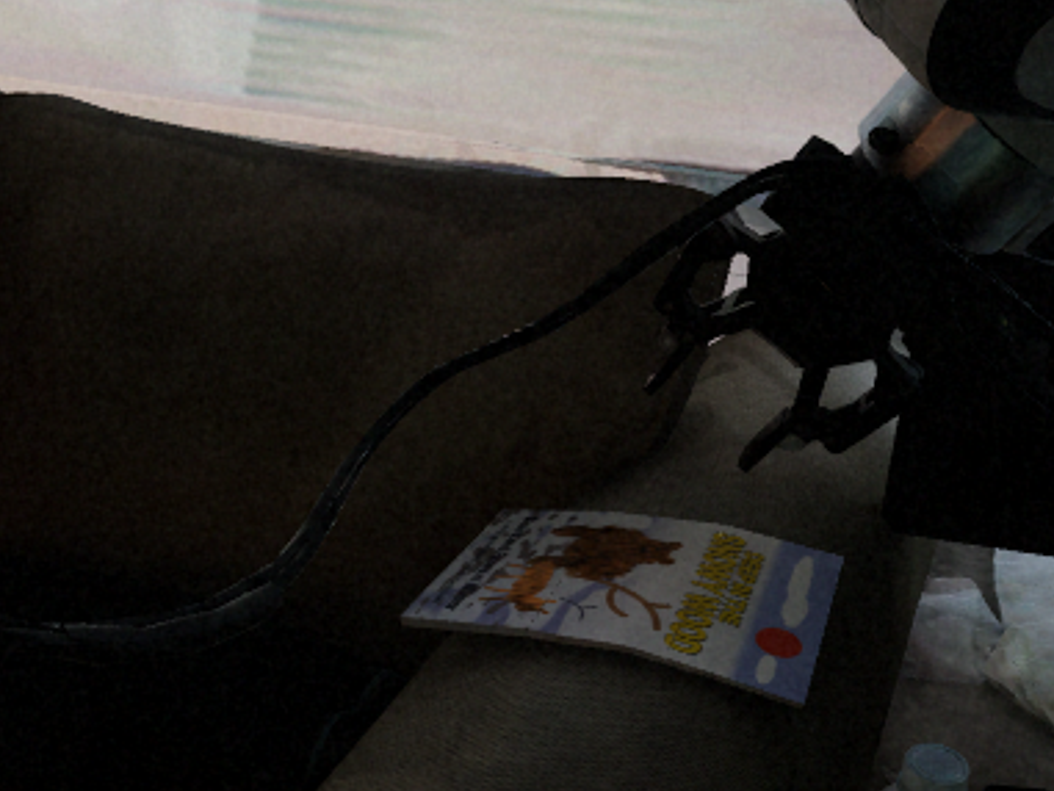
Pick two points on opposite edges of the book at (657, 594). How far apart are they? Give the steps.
Actual size ~ 22.6 cm
Endpoints: (460, 553), (824, 629)
Size in the image = sqrt((824 - 460)**2 + (629 - 553)**2) = 372 px
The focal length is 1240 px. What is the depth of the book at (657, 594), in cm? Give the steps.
Depth = focal length * actual size / size in the image = 1240 * 22.6 / 372 = 75.3 cm
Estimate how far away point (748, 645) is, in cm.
67.2
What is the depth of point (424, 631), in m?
0.96
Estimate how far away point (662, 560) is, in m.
0.74
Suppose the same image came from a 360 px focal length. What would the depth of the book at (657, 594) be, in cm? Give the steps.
Depth = focal length * actual size / size in the image = 360 * 22.6 / 372 = 21.9 cm
